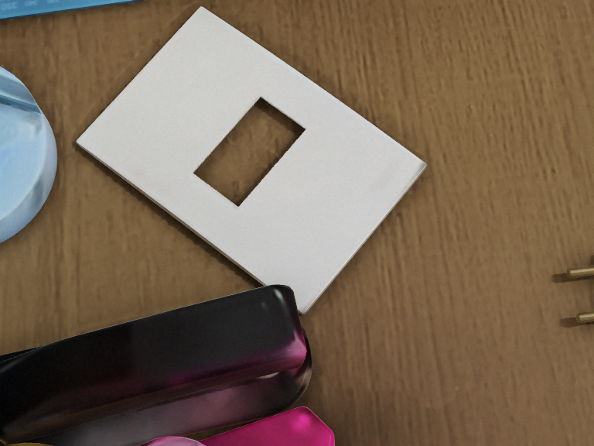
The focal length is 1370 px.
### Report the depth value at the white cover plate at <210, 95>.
It's about 23.3 inches away.

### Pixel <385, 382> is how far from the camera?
I'd say 21.7 inches.

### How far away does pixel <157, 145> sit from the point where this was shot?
Roughly 23.0 inches from the viewpoint.

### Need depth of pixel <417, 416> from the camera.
That's 21.4 inches.

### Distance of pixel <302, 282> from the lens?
22.1 inches from the camera.

